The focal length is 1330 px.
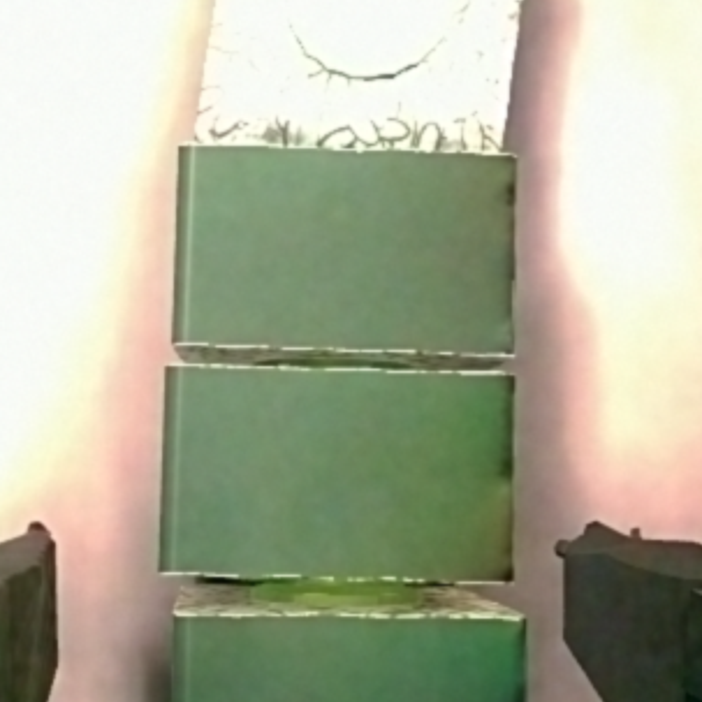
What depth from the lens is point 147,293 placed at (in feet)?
0.557

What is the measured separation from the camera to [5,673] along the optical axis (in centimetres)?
11.3

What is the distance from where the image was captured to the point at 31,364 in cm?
16.7

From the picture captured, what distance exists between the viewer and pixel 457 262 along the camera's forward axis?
13.6cm

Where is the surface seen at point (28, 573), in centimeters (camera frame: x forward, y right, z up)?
(11.8, -2.9, -2.0)

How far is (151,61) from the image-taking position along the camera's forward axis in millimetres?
173

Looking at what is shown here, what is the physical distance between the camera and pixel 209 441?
0.132 meters

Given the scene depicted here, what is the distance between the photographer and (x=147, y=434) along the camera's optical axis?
168 mm

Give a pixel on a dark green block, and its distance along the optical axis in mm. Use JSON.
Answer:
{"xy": [316, 485], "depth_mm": 133}

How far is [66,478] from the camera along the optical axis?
16.6 centimetres

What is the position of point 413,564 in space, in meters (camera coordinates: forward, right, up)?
(0.133, 0.006, -0.021)
